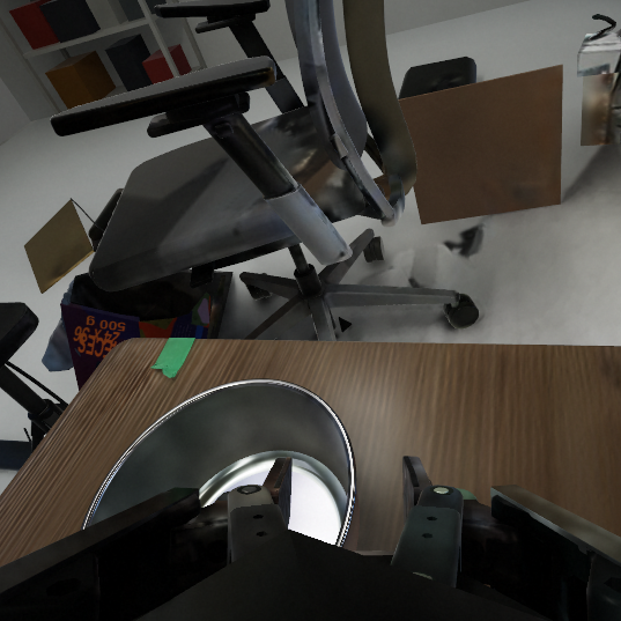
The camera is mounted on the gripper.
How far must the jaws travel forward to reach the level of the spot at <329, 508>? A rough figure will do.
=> Close to 5 centimetres.
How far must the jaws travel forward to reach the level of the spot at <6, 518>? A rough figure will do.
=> Close to 10 centimetres.
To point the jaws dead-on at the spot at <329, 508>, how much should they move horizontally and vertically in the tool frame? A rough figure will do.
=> The sideways and vertical offset from the gripper's axis to the spot at <329, 508> is 1 centimetre to the left and 3 centimetres down.
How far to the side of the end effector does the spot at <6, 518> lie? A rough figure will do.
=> Roughly 19 centimetres to the left.
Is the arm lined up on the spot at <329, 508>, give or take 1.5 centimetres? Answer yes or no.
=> No
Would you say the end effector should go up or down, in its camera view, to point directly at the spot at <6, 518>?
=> It has to go down to point at the spot at <6, 518>.
